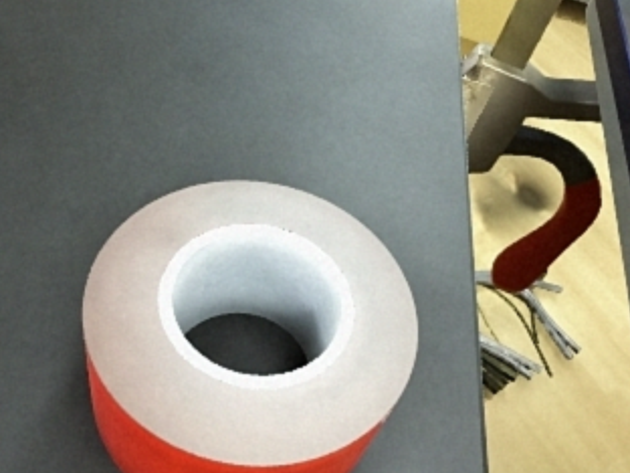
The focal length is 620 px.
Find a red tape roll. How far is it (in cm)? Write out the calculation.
Location: (162, 284)
Edges: (84, 351), (415, 351)
Apparent span = 415 - 84 = 331 px
Real span ≈ 4.8 cm
Depth = focal length · real span / apparent span = 620 · 4.8 / 331 = 9.0 cm
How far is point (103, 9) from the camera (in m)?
0.184
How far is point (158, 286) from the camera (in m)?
0.093
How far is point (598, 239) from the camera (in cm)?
128.3
